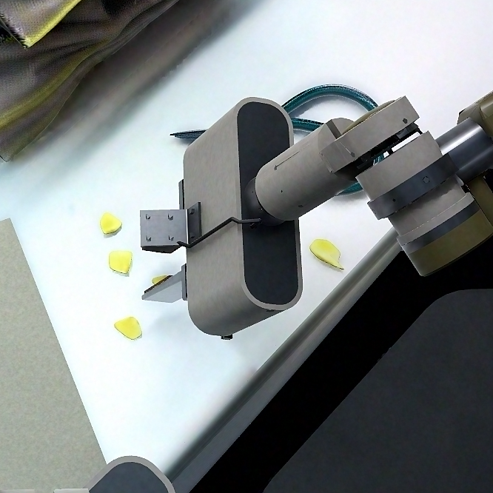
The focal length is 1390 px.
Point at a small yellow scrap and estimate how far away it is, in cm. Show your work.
Location: (325, 252)
Endpoints: (314, 240), (343, 269)
Size in pixels = √((343 - 314)² + (269 - 240)²) = 41 px
Real size ≈ 3.3 cm
Depth = focal length × real size / size in pixels = 1390 × 3.3 / 41 = 111.9 cm
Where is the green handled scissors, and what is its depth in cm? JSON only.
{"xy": [352, 93], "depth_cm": 117.2}
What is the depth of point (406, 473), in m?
1.48
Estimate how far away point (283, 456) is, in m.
1.84
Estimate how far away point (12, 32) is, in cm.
106.1
